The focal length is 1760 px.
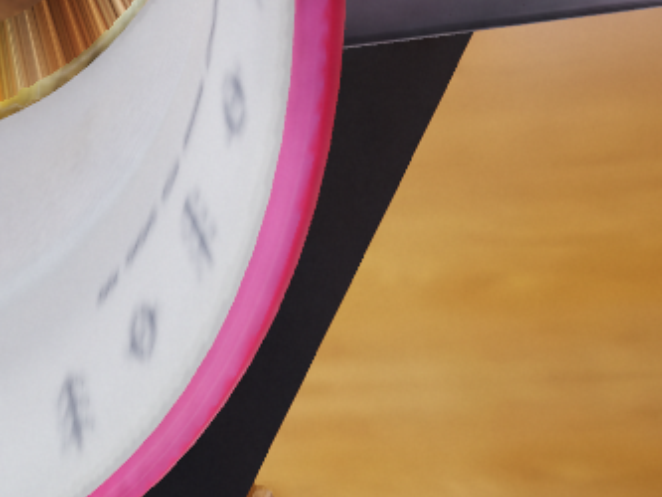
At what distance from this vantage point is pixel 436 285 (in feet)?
4.277

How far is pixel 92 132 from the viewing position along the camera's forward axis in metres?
0.210

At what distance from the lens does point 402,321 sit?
4.366ft

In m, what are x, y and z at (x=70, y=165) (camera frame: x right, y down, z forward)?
(-0.031, -0.010, 0.209)

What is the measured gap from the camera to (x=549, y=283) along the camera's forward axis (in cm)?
127.4

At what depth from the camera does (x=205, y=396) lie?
0.159 meters

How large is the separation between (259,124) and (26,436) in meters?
0.053

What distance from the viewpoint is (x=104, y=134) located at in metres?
0.206

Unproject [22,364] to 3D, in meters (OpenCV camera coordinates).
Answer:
(-0.033, 0.012, 0.186)

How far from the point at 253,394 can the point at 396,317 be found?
73.7cm

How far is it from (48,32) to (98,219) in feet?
0.151

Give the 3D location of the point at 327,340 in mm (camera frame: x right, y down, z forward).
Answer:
(-3, 71, 1362)

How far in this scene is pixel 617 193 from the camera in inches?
47.94

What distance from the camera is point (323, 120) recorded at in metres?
0.140

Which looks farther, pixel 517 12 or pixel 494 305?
pixel 494 305

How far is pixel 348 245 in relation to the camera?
0.687 m

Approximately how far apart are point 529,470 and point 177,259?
1.235m

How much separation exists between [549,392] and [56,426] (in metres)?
1.169

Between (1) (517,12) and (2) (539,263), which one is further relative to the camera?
(2) (539,263)

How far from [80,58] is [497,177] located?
102.7 cm
